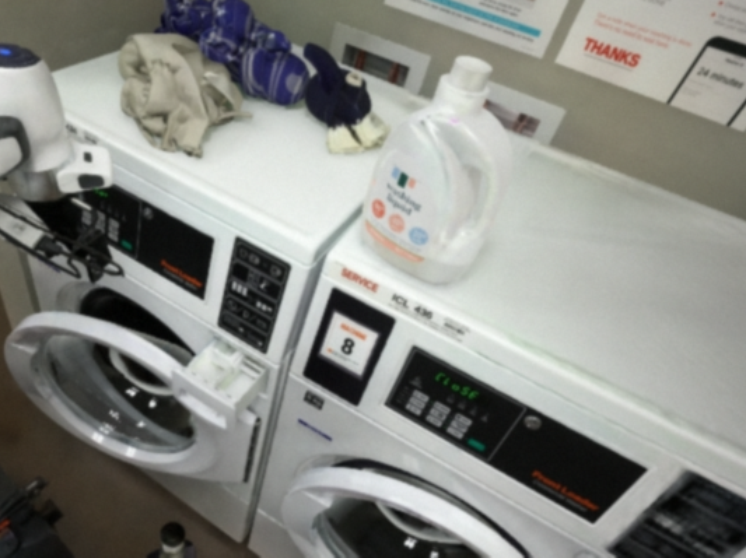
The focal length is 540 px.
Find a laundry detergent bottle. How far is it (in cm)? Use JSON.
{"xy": [466, 144], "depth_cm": 66.6}
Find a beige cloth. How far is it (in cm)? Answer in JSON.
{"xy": [157, 77], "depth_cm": 94.5}
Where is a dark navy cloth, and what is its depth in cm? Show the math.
Pixel: (339, 101)
Edges: (313, 43), (365, 151)
Size in the image = √((365 − 313)² + (151 − 43)²) = 120 px
Physical size ≈ 23.0 cm
Distance from the camera = focal length × physical size ÷ size in the image = 540 × 23.0 ÷ 120 = 103.5 cm
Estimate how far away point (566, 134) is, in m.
1.302
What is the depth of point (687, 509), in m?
0.710
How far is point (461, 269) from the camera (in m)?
0.775
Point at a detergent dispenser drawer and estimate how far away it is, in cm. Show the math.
Pixel: (206, 396)
Edges: (187, 365), (250, 403)
Size in the image = √((250 − 187)² + (403 − 365)²) = 74 px
Physical size ≈ 13.5 cm
Distance from the camera = focal length × physical size ÷ size in the image = 540 × 13.5 ÷ 74 = 98.5 cm
